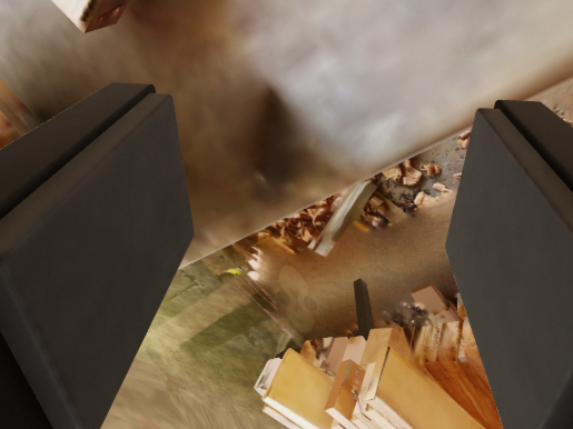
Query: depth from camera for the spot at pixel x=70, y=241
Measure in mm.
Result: 41 mm
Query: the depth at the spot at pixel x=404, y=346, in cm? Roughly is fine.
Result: 61 cm
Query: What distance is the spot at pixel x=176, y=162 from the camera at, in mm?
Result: 66 mm
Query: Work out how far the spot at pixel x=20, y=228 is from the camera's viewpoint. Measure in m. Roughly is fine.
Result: 0.04 m
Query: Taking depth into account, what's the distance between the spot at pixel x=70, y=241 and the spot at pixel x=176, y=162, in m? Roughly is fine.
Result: 0.03 m
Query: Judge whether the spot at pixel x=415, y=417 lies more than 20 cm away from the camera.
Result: Yes
